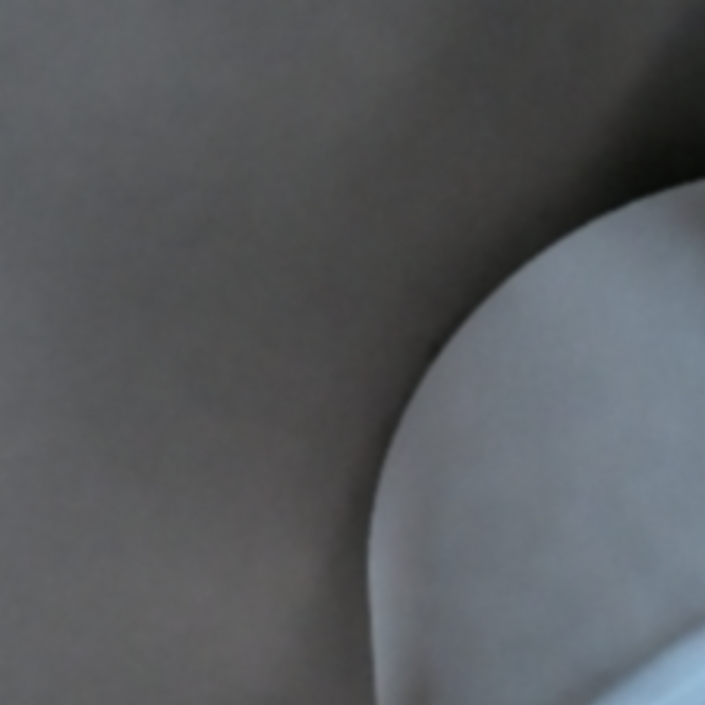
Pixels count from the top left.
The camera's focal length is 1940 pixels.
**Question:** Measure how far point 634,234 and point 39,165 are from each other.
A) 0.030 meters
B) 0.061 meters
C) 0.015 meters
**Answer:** B) 0.061 meters

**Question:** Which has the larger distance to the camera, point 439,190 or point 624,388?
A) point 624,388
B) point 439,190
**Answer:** B) point 439,190

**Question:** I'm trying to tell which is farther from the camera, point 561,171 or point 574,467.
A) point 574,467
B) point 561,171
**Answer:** B) point 561,171

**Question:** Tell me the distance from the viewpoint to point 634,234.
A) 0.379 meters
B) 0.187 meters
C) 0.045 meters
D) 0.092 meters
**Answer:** B) 0.187 meters

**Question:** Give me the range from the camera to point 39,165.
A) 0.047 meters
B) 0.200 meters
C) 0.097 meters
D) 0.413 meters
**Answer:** B) 0.200 meters

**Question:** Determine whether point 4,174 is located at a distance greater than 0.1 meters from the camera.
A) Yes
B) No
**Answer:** A) Yes

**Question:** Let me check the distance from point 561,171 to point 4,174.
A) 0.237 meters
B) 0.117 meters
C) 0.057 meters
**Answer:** C) 0.057 meters

